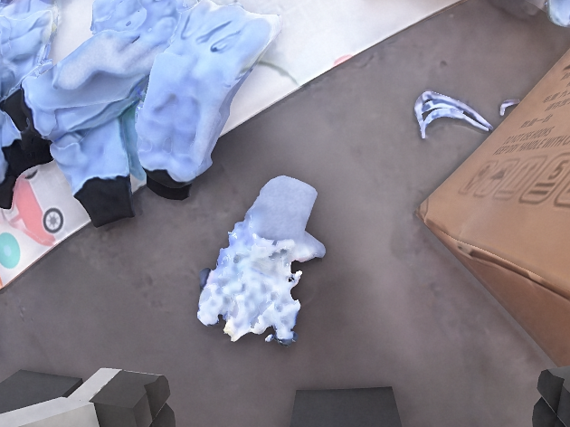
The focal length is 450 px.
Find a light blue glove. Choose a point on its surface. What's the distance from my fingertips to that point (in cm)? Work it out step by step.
Where the fingertips would meet: at (355, 407), depth ≈ 8.7 cm
Light blue glove: at (242, 274), depth ≈ 55.2 cm
Forward = object depth - fingertip depth = 55.2 - 8.7 = 46.5 cm
Right of the fingertips ≈ -13.1 cm
Down from the fingertips ≈ 4.4 cm
Total distance = √(forward² + right² + down²) = √(46.5² + (-13.1)² + 4.4²) = 48.5 cm
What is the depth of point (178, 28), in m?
0.51
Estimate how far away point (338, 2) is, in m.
0.57
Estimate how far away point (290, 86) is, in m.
0.57
